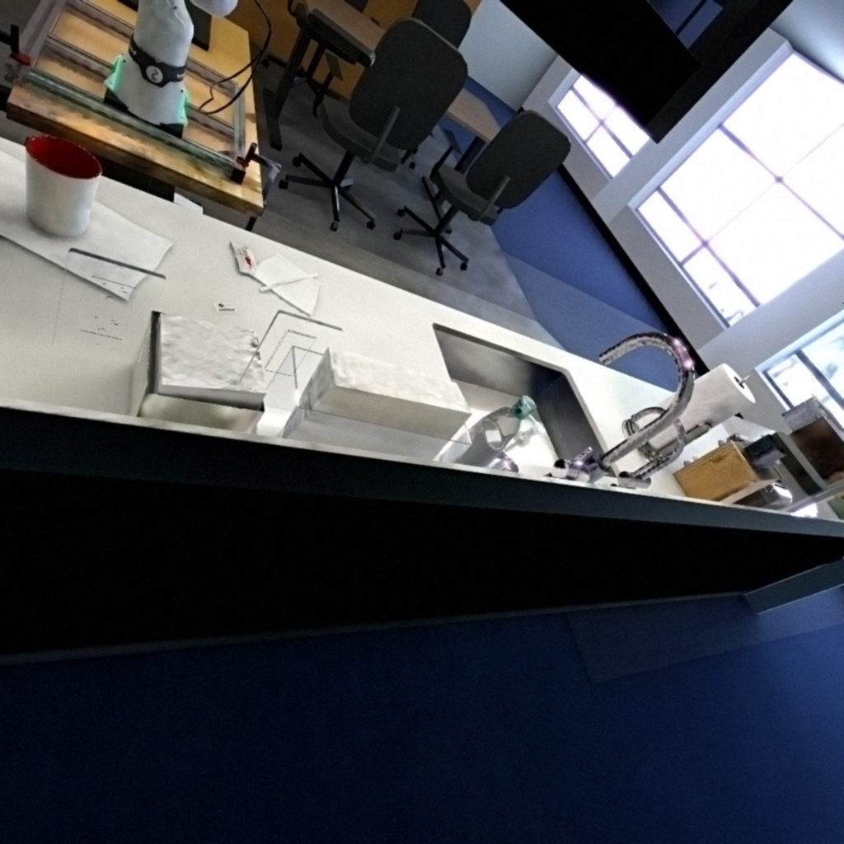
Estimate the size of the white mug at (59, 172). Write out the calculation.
Real size ≈ 13.6 cm
Endpoints: (43, 231), (68, 141)
Size in pixels = √((68 - 43)² + (231 - 141)²) = 93 px
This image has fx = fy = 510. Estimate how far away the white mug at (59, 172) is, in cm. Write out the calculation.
Distance = focal length · real size / size in pixels = 510 · 13.6 / 93 = 74.6 cm
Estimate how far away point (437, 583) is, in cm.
138.5
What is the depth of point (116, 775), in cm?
111.2
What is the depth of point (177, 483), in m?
0.71
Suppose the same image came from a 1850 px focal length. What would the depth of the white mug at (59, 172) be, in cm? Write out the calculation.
Distance = focal length · real size / size in pixels = 1850 · 13.6 / 93 = 270.5 cm
